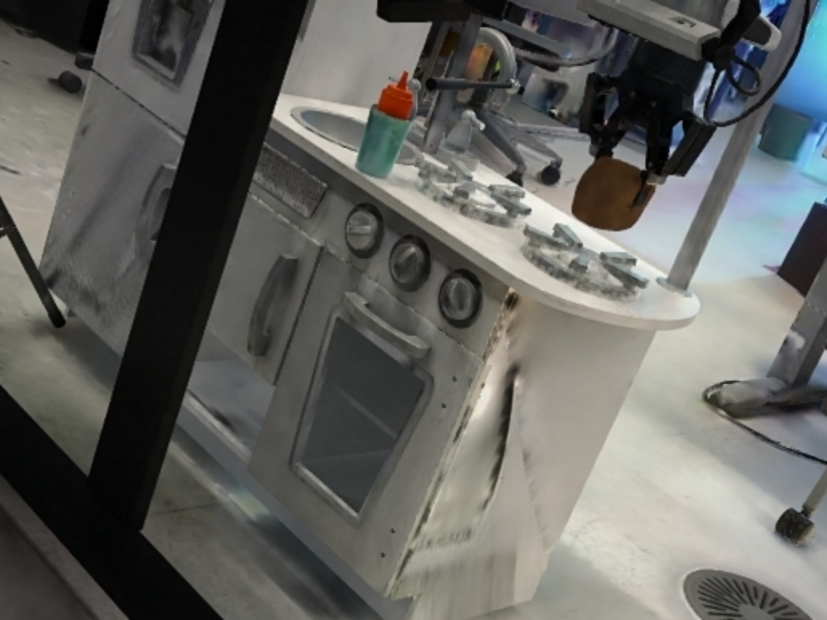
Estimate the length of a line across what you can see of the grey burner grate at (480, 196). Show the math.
Actual size ≈ 13.3 cm
Edges: (414, 166), (526, 217)
Apparent size = √((526 − 414)² + (217 − 166)²) = 123 px
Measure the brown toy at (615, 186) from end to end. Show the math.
Actual size ≈ 7.3 cm
Edges: (595, 229), (628, 162)
Apparent size = √((628 − 595)² + (229 − 162)²) = 75 px
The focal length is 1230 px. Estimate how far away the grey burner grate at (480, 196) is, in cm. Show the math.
Depth = focal length × actual size / apparent size = 1230 × 13.3 / 123 = 133.0 cm
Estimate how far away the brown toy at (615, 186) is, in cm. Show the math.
Depth = focal length × actual size / apparent size = 1230 × 7.3 / 75 = 119.7 cm
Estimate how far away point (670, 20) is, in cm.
108.4
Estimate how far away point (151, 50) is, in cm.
154.5
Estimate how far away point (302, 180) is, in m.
1.35
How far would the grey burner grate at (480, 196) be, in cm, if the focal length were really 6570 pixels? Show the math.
Depth = focal length × actual size / apparent size = 6570 × 13.3 / 123 = 710.4 cm
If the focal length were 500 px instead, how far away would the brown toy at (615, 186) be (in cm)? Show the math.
Depth = focal length × actual size / apparent size = 500 × 7.3 / 75 = 48.7 cm
